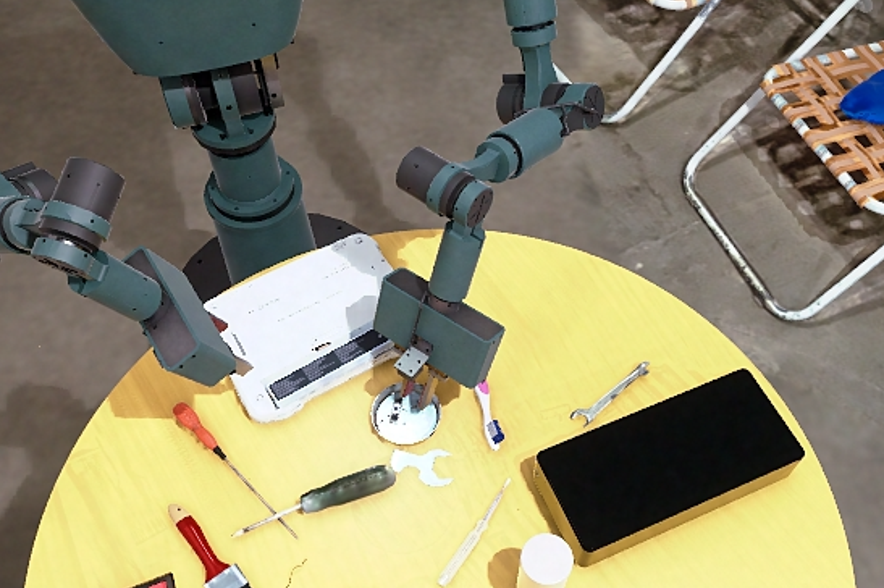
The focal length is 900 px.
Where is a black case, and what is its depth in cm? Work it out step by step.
Position in the image: (679, 461)
Endpoints: (551, 514), (778, 412)
Apparent span = sqrt((778 - 551)**2 + (514 - 412)**2) = 249 px
True span ~ 30.7 cm
Distance = focal length * true span / apparent span = 900 * 30.7 / 249 = 111.0 cm
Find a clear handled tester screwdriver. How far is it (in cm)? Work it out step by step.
Position in the image: (454, 564)
Endpoints: (439, 586), (500, 498)
Apparent span = sqrt((500 - 439)**2 + (586 - 498)**2) = 107 px
True span ~ 12.9 cm
Distance = focal length * true span / apparent span = 900 * 12.9 / 107 = 108.5 cm
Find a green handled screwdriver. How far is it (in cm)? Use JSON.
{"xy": [349, 488], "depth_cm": 107.2}
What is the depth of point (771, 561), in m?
1.062
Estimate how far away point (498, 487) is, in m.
1.108
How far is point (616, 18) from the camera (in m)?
2.733
